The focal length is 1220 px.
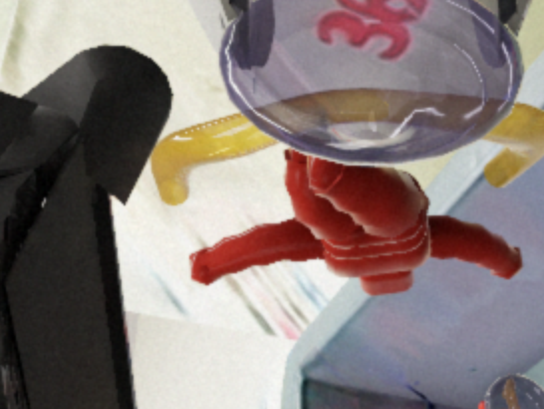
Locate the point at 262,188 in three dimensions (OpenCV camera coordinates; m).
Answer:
(-0.006, -0.010, 0.740)

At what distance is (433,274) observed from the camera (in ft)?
1.633

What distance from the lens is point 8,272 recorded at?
0.088m

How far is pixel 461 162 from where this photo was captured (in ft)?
1.468

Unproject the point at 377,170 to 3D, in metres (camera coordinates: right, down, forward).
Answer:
(0.014, -0.005, 0.163)

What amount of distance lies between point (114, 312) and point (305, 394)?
48.2 cm

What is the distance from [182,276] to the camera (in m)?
0.844

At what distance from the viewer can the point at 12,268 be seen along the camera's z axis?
0.089m

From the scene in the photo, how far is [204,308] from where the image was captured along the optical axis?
885mm

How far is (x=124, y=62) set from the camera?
100 millimetres

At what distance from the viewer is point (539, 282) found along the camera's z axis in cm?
49.6

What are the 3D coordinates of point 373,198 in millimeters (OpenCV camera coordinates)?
(14, -1, 163)

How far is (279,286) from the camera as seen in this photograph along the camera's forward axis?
33.45 inches
